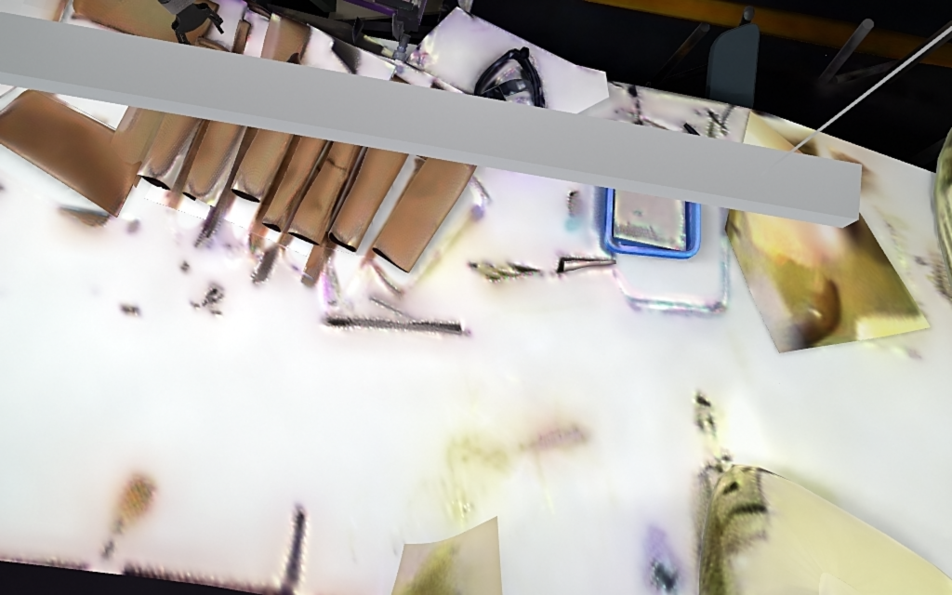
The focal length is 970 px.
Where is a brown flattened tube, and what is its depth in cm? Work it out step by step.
Pixel: (416, 229)
Endpoints: (403, 195), (443, 220)
Span in the image = √((443 - 403)² + (220 - 195)²) = 47 px
Physical span ≈ 10.5 cm
Depth = focal length · physical span / span in the image = 970 · 10.5 / 47 = 216.7 cm
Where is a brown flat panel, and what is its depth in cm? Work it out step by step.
Pixel: (83, 145)
Endpoints: (7, 105), (132, 184)
Span in the image = √((132 - 7)² + (184 - 105)²) = 148 px
Physical span ≈ 32.4 cm
Depth = focal length · physical span / span in the image = 970 · 32.4 / 148 = 212.4 cm
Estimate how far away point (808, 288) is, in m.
2.284
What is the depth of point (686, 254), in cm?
219.9
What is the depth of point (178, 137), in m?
2.113
